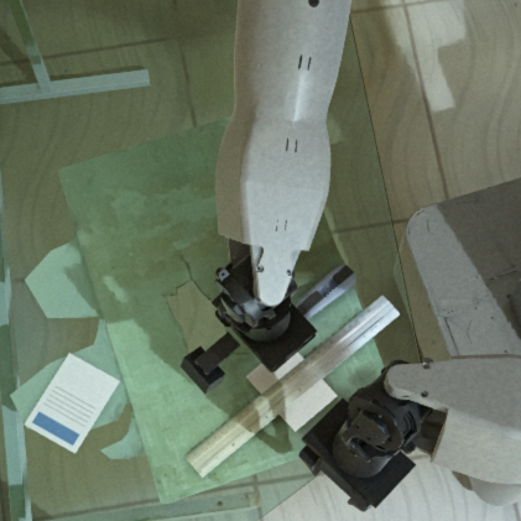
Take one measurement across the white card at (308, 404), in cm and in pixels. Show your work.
Physical span ~ 6.6 cm
Endpoints: (287, 423), (329, 387)
Apparent span = sqrt((329 - 287)**2 + (423 - 387)**2) = 55 px
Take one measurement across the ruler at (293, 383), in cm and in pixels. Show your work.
Physical span ~ 30.5 cm
Endpoints: (193, 467), (391, 304)
Apparent span = sqrt((391 - 193)**2 + (467 - 304)**2) = 256 px
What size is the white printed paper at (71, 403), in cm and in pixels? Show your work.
Physical span ~ 9.9 cm
Endpoints: (49, 439), (94, 367)
Apparent span = sqrt((94 - 49)**2 + (439 - 367)**2) = 85 px
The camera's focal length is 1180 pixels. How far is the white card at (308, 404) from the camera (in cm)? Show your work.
Distance = focal length * physical span / apparent span = 1180 * 6.6 / 55 = 141.6 cm
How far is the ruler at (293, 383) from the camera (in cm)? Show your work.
Distance = focal length * physical span / apparent span = 1180 * 30.5 / 256 = 140.6 cm
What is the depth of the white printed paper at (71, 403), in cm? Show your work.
Distance = focal length * physical span / apparent span = 1180 * 9.9 / 85 = 137.4 cm
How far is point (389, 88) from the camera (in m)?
2.307
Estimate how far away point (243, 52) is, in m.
1.100
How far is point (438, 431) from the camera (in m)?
1.129
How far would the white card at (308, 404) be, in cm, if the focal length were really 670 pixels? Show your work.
Distance = focal length * physical span / apparent span = 670 * 6.6 / 55 = 80.4 cm
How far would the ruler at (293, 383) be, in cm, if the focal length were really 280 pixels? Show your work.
Distance = focal length * physical span / apparent span = 280 * 30.5 / 256 = 33.4 cm
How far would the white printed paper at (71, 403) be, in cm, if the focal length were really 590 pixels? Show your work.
Distance = focal length * physical span / apparent span = 590 * 9.9 / 85 = 68.7 cm
